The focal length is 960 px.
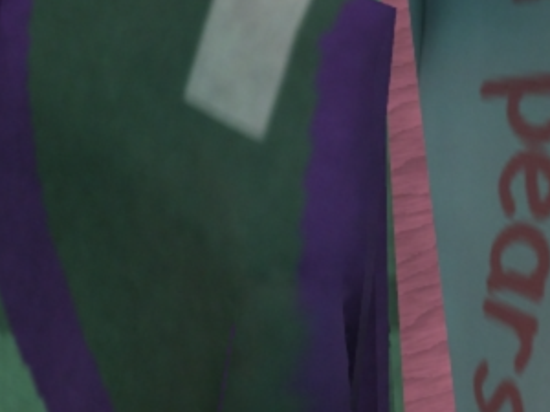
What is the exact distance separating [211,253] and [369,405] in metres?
0.05

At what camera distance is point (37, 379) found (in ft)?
0.46

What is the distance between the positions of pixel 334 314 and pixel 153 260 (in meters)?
0.03

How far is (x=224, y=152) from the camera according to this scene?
0.349ft

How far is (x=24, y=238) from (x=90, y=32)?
0.03m

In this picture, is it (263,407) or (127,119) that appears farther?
(127,119)

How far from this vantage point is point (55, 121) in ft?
0.42

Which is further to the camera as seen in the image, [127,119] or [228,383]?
[127,119]

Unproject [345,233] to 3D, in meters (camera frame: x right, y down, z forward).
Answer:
(0.007, 0.003, 0.100)

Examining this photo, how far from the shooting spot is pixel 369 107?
0.10 metres

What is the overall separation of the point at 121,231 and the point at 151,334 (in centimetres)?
1.3

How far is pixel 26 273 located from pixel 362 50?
0.201 ft

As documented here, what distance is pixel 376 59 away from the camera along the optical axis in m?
0.10

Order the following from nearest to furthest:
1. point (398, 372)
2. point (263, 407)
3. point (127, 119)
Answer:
1. point (263, 407)
2. point (127, 119)
3. point (398, 372)

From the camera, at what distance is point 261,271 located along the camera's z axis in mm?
97

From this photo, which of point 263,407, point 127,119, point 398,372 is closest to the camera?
point 263,407

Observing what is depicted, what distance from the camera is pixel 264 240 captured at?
3.91 inches

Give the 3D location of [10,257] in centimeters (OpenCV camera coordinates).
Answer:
(-3.8, 0.7, 13.8)

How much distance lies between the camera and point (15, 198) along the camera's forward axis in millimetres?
135

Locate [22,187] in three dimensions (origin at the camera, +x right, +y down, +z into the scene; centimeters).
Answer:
(-3.5, -0.3, 13.4)

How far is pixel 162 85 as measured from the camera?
0.12 m
